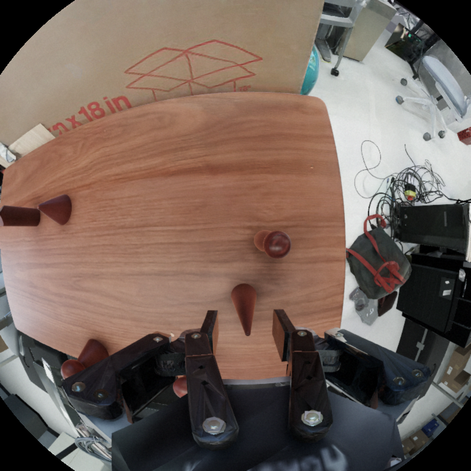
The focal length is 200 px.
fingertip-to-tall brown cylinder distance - 0.303 meters.
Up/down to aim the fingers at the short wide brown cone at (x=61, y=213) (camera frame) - Up.
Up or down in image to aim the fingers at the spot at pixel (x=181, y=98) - Up.
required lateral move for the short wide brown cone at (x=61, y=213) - Left.
